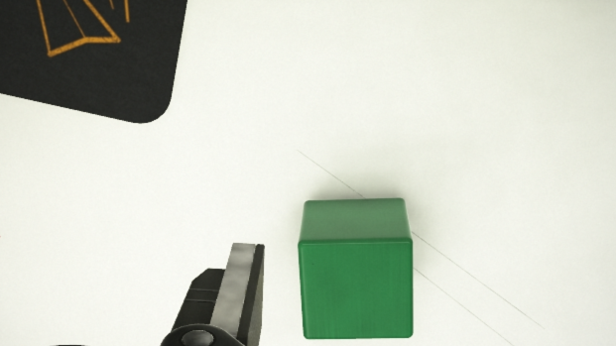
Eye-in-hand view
distance camera to pixel [542, 114]: 33.1cm
measured depth of the green cube at [364, 238]: 30.6cm
d(the green cube at [364, 238], pixel [285, 18]): 10.4cm
depth of pixel [476, 247]: 35.6cm
camera depth of pixel [33, 11]: 32.5cm
range pixel [485, 94] to pixel [476, 247]: 7.7cm
